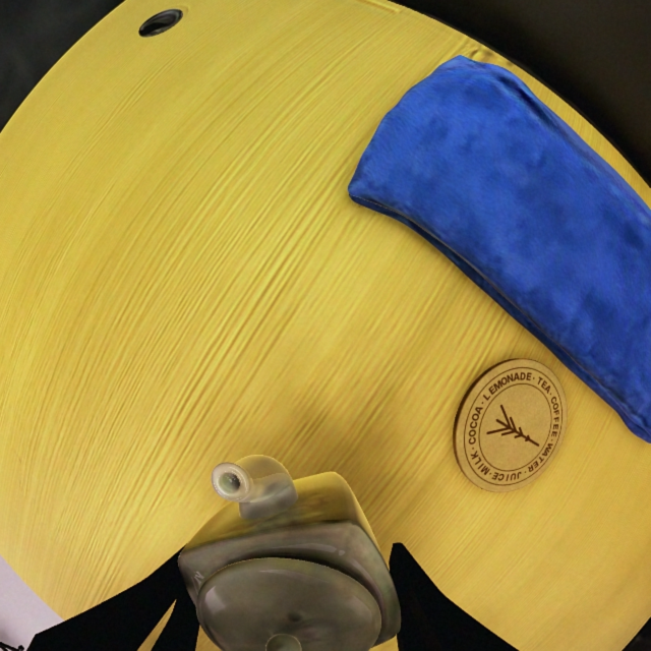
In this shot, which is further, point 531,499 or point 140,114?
point 140,114

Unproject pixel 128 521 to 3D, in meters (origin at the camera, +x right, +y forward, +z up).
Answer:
(-0.152, 0.189, -0.151)

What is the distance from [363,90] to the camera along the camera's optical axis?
21.1 cm

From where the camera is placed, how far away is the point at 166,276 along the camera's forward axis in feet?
0.661

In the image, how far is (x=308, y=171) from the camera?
0.206 meters

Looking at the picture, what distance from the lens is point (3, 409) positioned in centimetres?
19.5

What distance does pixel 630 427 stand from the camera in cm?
18.6

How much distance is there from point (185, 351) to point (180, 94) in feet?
0.717

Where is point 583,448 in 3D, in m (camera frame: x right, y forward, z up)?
(0.206, 0.191, -0.098)

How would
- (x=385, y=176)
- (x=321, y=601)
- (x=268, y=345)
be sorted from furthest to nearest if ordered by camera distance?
(x=268, y=345) → (x=385, y=176) → (x=321, y=601)

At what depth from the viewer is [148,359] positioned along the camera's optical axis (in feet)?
0.648

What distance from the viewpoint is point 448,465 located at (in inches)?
7.57

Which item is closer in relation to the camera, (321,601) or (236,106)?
(321,601)

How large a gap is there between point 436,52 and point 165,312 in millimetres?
321

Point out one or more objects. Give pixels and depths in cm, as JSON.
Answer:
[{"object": "brown coaster", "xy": [496, 418], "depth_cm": 18.8}, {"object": "blue towel", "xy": [523, 199], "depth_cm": 16.8}]

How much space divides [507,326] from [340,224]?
0.429ft

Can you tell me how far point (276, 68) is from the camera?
0.213 meters

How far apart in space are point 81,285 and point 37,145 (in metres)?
0.200
